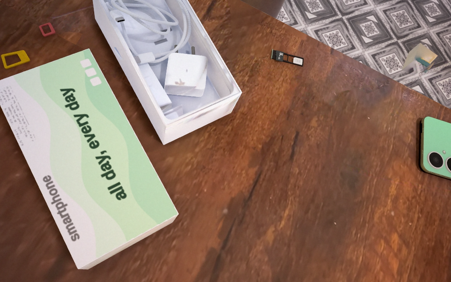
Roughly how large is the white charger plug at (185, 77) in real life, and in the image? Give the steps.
Physical span ≈ 4.6 cm
Edge pixels: (183, 95), (188, 54)
Apparent span = √((188 - 183)² + (95 - 54)²) = 41 px
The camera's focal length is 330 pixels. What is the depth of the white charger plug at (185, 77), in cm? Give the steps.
Distance = focal length · physical span / apparent span = 330 · 4.6 / 41 = 37.0 cm
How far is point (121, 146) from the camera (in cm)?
30.5
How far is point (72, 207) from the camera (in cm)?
27.9
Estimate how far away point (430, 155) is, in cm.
42.0
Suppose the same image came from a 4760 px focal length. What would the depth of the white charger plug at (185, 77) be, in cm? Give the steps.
Distance = focal length · physical span / apparent span = 4760 · 4.6 / 41 = 534.0 cm
